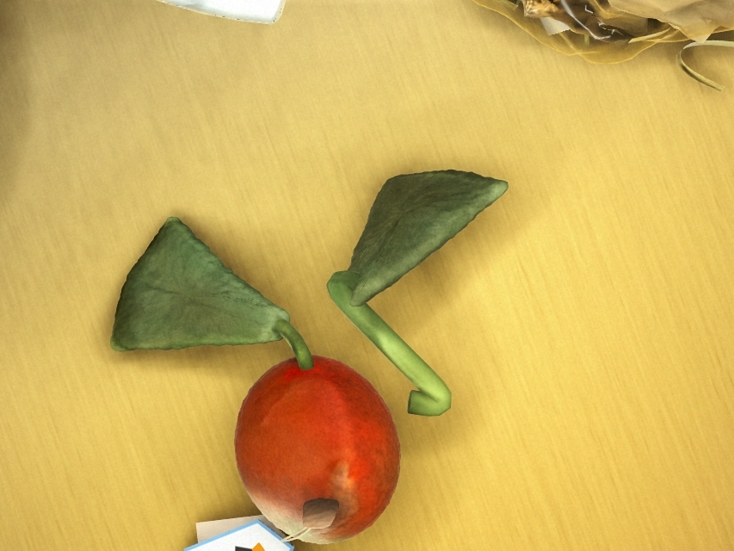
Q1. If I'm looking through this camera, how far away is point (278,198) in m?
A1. 1.53 m.

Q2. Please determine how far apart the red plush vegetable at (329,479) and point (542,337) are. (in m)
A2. 0.14 m.

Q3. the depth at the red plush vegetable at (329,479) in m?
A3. 1.44 m.

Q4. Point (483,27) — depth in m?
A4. 1.54 m.

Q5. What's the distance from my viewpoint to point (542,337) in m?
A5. 1.53 m.

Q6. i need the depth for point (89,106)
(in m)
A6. 1.54 m.

